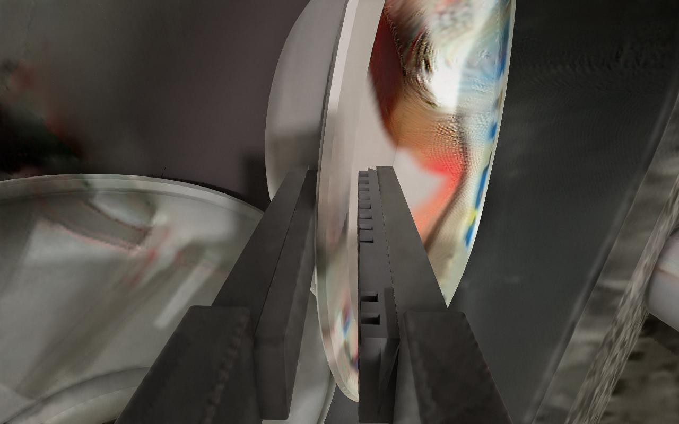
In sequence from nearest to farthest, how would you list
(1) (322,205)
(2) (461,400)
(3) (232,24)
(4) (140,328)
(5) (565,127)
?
(2) (461,400) → (1) (322,205) → (4) (140,328) → (3) (232,24) → (5) (565,127)

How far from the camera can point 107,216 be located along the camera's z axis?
12.3 centimetres

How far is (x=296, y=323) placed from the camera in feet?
0.17

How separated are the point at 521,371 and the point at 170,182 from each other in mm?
175

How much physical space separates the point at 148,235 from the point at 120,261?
0.035 feet

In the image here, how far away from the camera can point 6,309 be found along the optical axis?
4.35 inches

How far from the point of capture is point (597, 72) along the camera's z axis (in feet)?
0.67

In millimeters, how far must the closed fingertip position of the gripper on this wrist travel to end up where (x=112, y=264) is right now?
77

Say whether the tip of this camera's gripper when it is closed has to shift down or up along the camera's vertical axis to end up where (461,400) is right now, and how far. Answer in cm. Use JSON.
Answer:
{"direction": "down", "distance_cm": 1.8}

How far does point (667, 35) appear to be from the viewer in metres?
0.18

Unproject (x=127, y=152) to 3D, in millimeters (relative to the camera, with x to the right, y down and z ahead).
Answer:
(-73, -20, 148)

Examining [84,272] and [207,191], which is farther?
[207,191]

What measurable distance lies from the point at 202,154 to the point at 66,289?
6.9 centimetres

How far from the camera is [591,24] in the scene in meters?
0.20

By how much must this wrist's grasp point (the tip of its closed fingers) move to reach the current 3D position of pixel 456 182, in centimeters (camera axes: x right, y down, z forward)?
(5.5, -1.0, 10.9)

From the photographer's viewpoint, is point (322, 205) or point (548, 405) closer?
point (322, 205)

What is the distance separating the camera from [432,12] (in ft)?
0.55

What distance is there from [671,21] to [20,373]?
0.867 ft

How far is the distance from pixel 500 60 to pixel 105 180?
0.16m

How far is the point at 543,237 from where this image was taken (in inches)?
8.22

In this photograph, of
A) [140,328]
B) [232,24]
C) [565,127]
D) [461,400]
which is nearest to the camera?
[461,400]

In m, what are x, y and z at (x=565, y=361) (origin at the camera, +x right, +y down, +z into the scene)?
(0.103, 0.068, 0.194)

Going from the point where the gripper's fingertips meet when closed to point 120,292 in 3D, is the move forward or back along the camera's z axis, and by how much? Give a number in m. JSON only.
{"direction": "forward", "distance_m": 0.035}

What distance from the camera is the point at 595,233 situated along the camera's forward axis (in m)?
0.20

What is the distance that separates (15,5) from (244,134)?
81 mm

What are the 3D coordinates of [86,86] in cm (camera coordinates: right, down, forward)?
(-7.9, -3.9, 13.4)

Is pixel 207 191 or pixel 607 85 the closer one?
pixel 207 191
